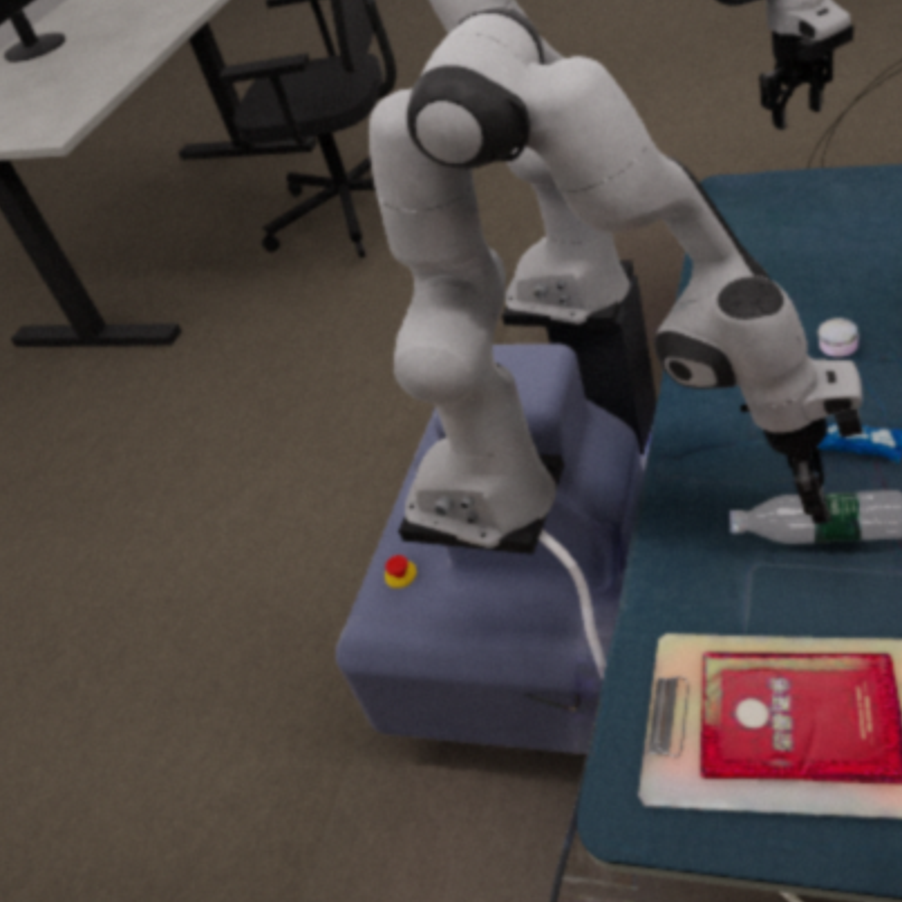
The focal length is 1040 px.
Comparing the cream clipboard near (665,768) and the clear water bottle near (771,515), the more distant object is the clear water bottle.
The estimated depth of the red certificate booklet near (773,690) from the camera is 1.2 m.
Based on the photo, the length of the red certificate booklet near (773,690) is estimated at 0.2 m.
